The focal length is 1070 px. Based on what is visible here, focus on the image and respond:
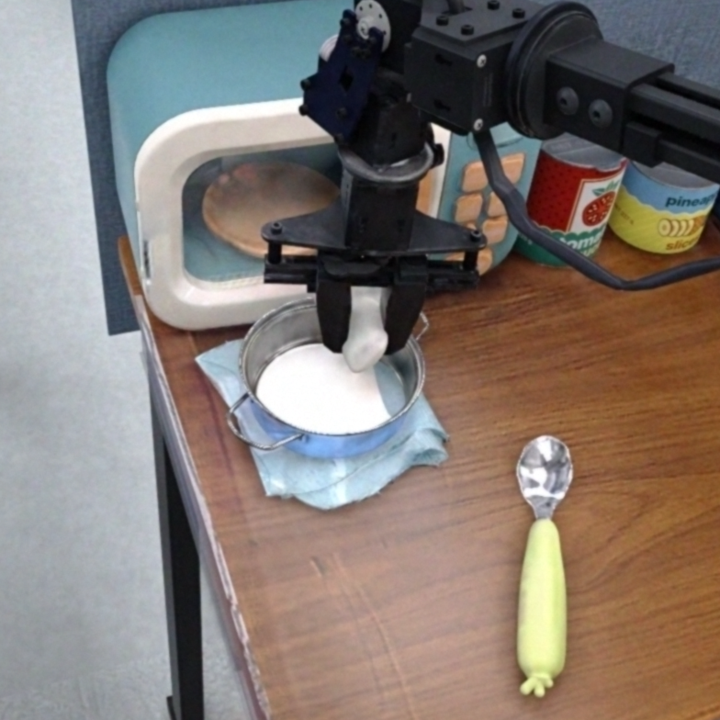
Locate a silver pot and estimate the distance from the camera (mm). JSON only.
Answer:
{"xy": [282, 368], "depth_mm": 611}

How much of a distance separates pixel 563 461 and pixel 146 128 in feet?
0.92

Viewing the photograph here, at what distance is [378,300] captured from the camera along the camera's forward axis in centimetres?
53.8

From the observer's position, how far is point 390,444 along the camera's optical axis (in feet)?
1.91

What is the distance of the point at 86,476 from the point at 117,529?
0.302 ft

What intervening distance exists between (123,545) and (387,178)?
3.178ft

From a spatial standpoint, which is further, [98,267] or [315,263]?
[98,267]

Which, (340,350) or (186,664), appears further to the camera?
(186,664)

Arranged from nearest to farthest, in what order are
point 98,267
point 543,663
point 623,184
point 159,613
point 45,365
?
point 543,663 → point 623,184 → point 159,613 → point 45,365 → point 98,267

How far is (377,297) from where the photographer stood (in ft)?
1.77

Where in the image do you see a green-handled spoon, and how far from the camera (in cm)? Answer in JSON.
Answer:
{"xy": [540, 601], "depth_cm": 51.9}

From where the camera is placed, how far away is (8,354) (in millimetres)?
1501

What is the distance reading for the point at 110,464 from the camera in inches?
54.85

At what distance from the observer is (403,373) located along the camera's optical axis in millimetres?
608

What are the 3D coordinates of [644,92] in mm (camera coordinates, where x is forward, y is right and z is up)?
(327, 87, 82)

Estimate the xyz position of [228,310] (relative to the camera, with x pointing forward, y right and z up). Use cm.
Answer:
(62.4, -7.7, 2.9)

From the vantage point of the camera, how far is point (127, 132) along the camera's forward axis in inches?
21.84

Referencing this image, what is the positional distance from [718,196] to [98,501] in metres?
0.89

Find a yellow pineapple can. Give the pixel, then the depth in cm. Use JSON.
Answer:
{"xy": [652, 222], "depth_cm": 70.5}

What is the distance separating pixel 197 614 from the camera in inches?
36.88
